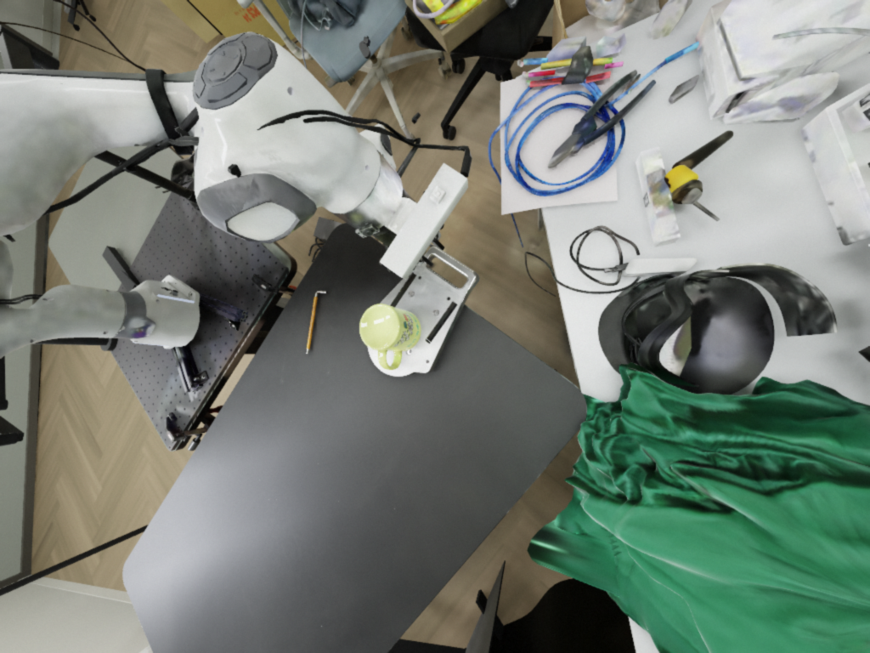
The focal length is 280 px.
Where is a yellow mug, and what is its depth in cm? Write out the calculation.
Position in the image: (381, 320)
Endpoints: (363, 313), (408, 349)
Apparent size = √((408 − 363)² + (349 − 313)²) = 58 px
Physical size ≈ 11.5 cm
Depth = focal length × physical size ÷ apparent size = 280 × 11.5 ÷ 58 = 55.5 cm
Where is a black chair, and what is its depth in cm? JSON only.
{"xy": [500, 32], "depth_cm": 92.4}
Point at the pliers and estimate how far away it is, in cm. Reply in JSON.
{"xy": [583, 127], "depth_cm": 53.3}
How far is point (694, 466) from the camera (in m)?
0.349
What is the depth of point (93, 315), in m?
0.593
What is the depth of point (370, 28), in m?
1.100
